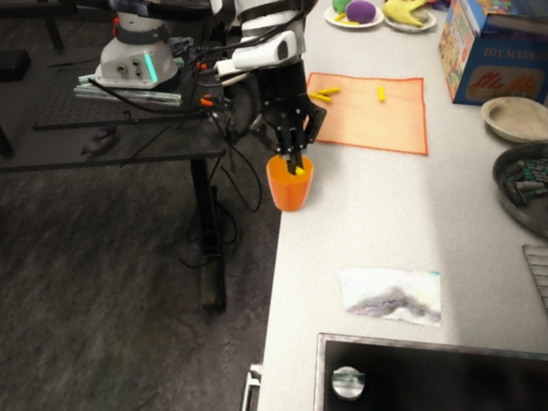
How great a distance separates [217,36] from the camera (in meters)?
2.159

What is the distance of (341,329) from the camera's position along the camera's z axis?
0.619m

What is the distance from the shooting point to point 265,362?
1.920 feet

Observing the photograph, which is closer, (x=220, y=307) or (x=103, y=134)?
(x=103, y=134)

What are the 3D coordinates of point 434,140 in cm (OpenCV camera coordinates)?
(33.3, -13.5, 92.5)

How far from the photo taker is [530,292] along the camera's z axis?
0.662 meters

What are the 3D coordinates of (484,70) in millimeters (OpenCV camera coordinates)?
(454, -290, 957)

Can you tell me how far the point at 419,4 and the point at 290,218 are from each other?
0.873m

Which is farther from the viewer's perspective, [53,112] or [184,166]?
[184,166]

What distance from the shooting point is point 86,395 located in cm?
142.6

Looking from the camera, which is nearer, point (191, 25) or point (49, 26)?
point (49, 26)

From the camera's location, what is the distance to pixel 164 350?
1533 millimetres

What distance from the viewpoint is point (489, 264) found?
0.698 meters

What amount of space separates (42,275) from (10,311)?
166 millimetres

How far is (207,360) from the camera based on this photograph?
1.508m

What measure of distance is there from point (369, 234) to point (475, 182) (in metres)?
0.253

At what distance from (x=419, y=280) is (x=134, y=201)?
1.605 m
